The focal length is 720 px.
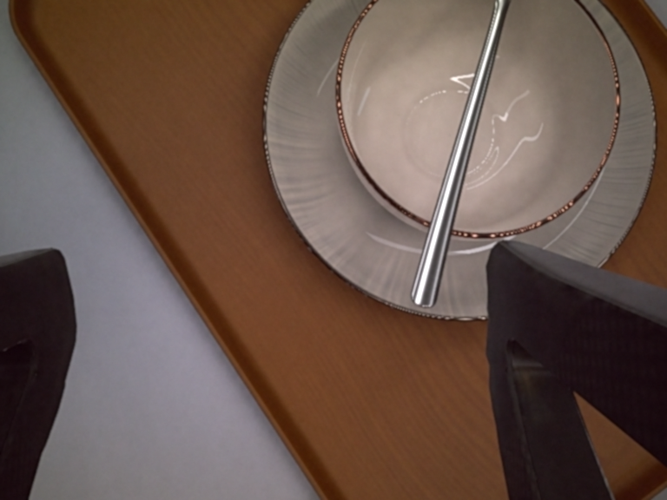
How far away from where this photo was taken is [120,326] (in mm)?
340

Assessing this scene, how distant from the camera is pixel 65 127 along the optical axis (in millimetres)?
352

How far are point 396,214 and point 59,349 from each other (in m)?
0.207

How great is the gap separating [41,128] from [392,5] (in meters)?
0.181

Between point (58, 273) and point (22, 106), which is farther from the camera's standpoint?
point (22, 106)

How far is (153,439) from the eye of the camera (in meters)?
0.333

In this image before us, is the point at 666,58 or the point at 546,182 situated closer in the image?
the point at 546,182

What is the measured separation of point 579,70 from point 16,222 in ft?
0.880

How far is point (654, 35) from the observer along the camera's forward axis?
1.171 feet

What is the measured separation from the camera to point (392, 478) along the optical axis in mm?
332

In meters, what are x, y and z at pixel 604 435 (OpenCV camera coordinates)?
(0.127, 0.087, 0.338)

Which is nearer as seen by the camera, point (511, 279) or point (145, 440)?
point (511, 279)

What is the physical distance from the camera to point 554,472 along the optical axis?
79 millimetres

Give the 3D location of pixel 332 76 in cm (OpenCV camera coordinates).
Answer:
(-0.1, -8.4, 34.8)

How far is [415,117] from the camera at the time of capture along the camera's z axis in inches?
13.43

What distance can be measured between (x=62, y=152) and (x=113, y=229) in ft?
0.151

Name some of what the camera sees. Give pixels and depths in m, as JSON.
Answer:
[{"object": "silver metal spoon", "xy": [424, 289], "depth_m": 0.269}]

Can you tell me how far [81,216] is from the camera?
1.135ft
